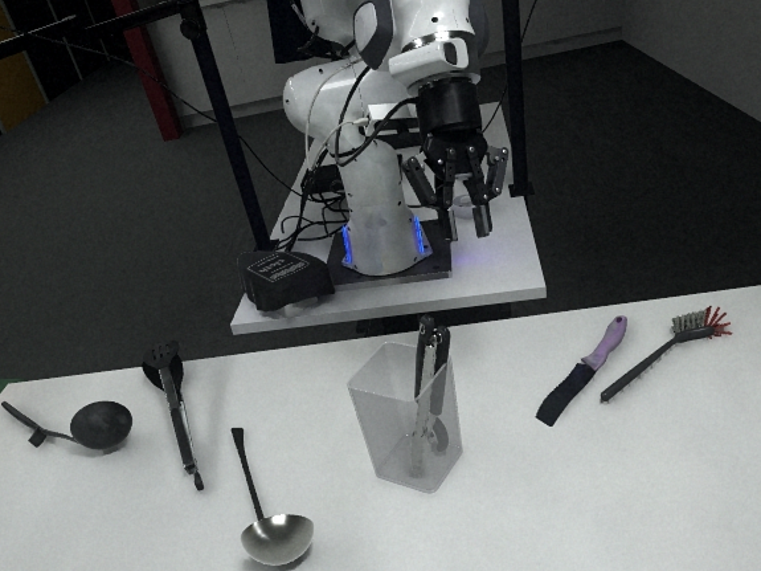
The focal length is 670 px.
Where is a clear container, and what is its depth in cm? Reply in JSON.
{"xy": [420, 459], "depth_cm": 84.6}
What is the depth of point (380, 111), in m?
0.844
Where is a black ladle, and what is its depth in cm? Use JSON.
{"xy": [111, 423], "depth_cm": 104.6}
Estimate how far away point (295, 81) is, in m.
1.148
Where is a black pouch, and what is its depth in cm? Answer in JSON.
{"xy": [278, 288], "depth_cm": 124.3}
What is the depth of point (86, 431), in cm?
103.6
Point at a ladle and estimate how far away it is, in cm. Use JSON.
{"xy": [264, 545], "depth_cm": 78.1}
